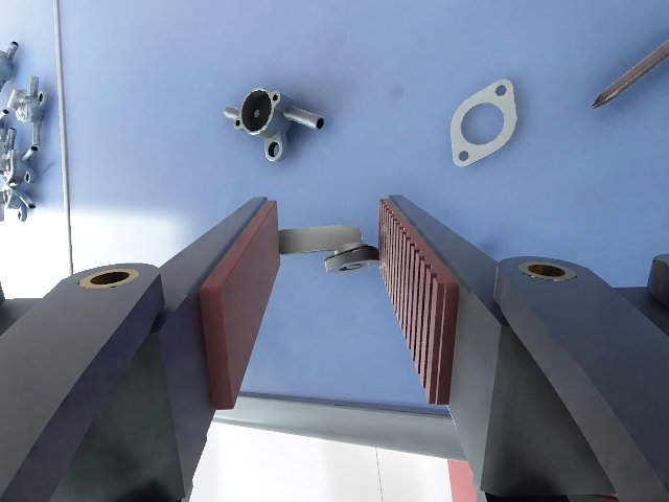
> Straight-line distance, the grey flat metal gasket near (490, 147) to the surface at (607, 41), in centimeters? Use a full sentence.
The grey flat metal gasket near (490, 147) and the surface at (607, 41) are 4.1 cm apart.
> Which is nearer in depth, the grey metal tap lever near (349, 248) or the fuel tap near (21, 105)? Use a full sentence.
Of the grey metal tap lever near (349, 248) and the fuel tap near (21, 105), nearest the camera position is the grey metal tap lever.
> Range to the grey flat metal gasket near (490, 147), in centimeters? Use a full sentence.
The grey flat metal gasket near (490, 147) appears at a camera distance of 13.0 cm.
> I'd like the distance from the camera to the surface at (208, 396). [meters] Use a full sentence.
In camera coordinates, the surface at (208, 396) has a depth of 0.060 m.
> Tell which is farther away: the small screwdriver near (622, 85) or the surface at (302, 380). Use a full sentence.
Given the small screwdriver near (622, 85) and the surface at (302, 380), the farther one from the lens is the surface at (302, 380).
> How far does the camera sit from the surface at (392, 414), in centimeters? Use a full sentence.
The z-distance from the camera to the surface at (392, 414) is 14.9 cm.
